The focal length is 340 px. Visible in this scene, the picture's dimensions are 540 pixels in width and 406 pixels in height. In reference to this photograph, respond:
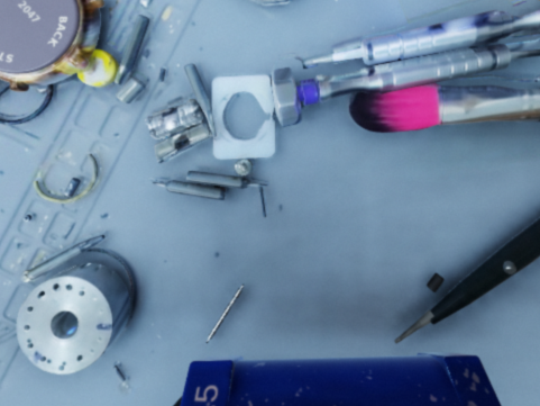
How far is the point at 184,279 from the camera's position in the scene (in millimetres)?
145

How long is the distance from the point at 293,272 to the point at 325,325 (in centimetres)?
2.3

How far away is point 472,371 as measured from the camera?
8.9 cm

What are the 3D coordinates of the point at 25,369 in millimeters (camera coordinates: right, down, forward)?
(-88, 56, 156)

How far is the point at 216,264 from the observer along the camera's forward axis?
0.469ft

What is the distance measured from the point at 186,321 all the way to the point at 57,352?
41 mm

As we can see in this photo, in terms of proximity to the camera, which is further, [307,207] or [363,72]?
[307,207]

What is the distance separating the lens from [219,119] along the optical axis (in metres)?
0.129

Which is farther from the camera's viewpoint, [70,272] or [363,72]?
[70,272]

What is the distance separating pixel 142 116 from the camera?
134 millimetres

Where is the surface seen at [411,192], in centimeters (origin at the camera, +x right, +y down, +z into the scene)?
(5.7, -0.6, 13.1)

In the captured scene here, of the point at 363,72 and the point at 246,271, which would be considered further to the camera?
the point at 246,271

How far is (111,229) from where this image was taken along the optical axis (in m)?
0.144

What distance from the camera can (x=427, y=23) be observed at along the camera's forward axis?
11.7cm

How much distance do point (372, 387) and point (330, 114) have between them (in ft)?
0.279

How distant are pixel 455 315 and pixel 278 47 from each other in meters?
0.125

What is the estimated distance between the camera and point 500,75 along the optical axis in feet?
0.390

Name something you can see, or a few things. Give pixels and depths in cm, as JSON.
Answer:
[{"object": "round watch", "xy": [34, 24], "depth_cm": 11.5}, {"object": "pink tipped brush", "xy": [412, 116], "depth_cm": 11.7}]
